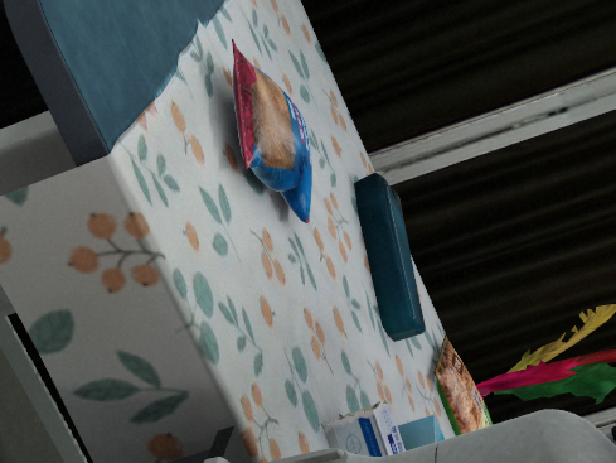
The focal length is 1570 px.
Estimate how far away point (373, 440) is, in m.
1.241
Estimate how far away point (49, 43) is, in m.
1.008
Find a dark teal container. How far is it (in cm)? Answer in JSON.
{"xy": [387, 264], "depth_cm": 156.9}
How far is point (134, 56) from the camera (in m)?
1.139
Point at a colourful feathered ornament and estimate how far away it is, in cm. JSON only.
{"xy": [547, 381], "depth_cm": 175.3}
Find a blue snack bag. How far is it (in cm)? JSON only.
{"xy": [276, 123], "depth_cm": 129.6}
